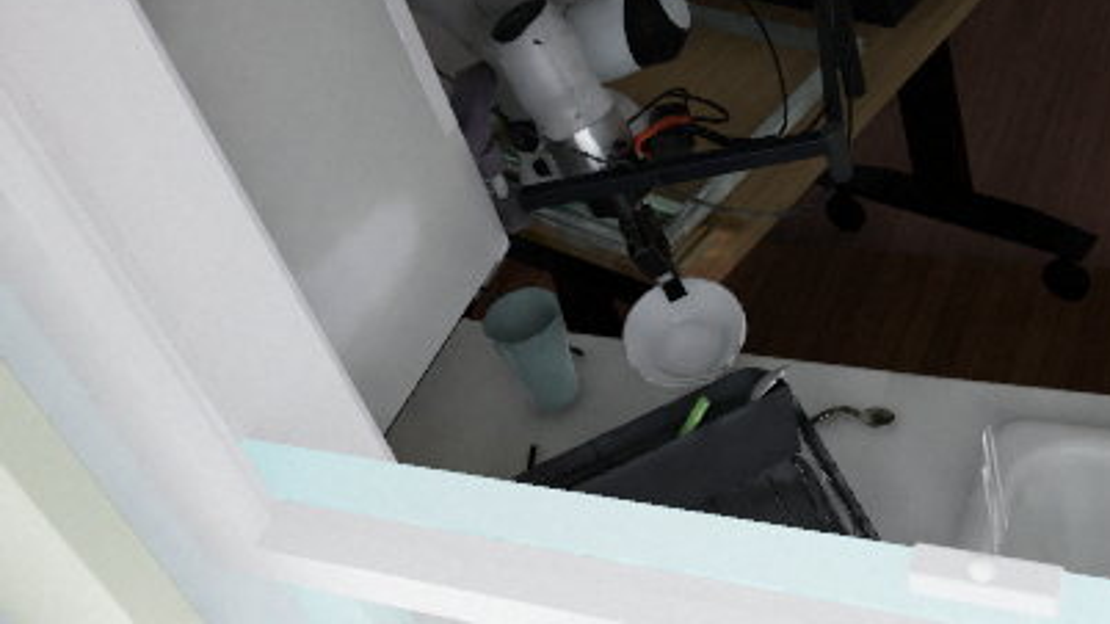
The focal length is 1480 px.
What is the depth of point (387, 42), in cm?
102.3
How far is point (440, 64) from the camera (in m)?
3.226
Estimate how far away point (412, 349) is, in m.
1.073
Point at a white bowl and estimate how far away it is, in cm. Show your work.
Position in the image: (683, 340)
Edge pixels: (641, 375), (726, 290)
Apparent size = √((726 - 641)² + (375 - 290)²) = 120 px
Physical size ≈ 13.3 cm
Distance = focal length × physical size / apparent size = 1480 × 13.3 / 120 = 164.0 cm
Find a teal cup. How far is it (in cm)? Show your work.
Position in the image: (539, 324)
Edge pixels: (514, 289), (544, 411)
Apparent size = √((544 - 514)² + (411 - 289)²) = 126 px
Physical size ≈ 14.4 cm
Distance = focal length × physical size / apparent size = 1480 × 14.4 / 126 = 169.1 cm
